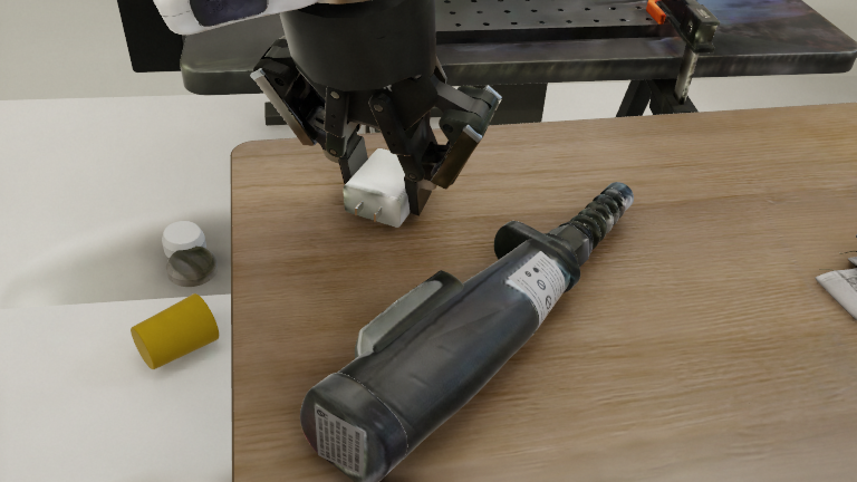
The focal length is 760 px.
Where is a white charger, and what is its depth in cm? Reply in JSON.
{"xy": [386, 204], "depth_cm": 46.0}
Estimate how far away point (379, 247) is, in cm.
45.8
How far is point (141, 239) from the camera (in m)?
1.522
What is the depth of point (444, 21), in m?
0.667
